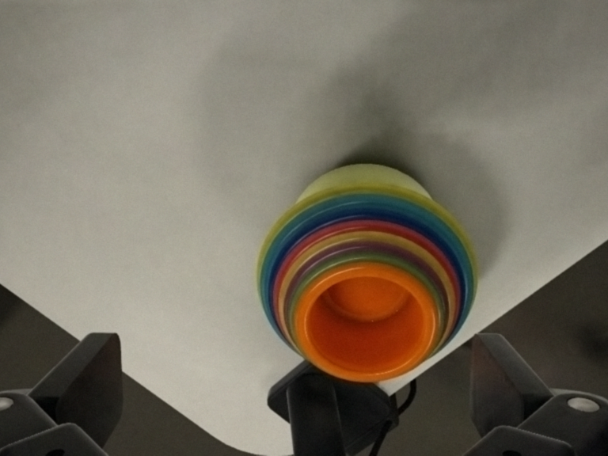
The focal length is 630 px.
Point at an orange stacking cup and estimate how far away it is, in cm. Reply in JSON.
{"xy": [344, 311], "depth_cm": 25.2}
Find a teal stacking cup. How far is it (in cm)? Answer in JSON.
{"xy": [376, 200], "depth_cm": 22.2}
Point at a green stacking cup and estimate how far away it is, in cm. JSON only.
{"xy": [438, 301], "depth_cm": 21.6}
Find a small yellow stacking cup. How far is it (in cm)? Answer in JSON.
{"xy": [451, 298], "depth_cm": 22.4}
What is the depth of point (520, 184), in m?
0.270
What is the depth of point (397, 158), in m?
0.269
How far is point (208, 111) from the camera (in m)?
0.265
